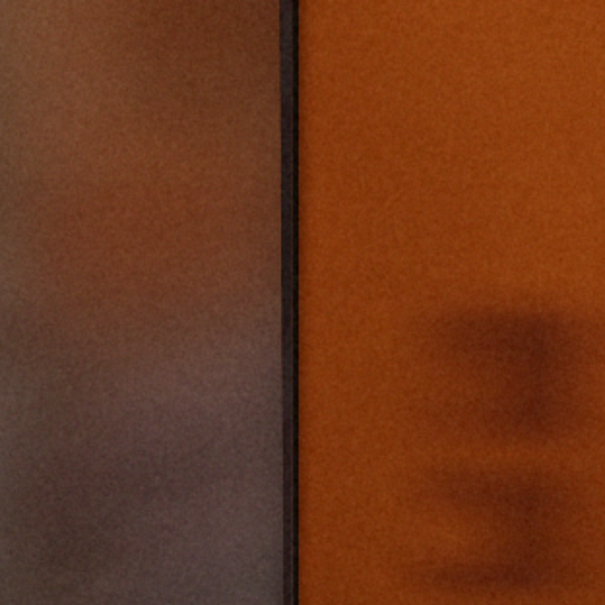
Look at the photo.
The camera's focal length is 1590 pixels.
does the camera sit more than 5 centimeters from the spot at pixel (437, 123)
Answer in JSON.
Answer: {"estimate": true}
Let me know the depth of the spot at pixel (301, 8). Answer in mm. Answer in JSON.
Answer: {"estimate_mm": 107}
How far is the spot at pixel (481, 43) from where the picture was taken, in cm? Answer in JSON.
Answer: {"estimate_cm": 11}
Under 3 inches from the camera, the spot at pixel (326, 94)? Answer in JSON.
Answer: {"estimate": false}
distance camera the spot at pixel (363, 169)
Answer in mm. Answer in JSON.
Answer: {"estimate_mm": 110}
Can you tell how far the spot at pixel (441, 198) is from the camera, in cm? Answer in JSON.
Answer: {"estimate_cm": 11}
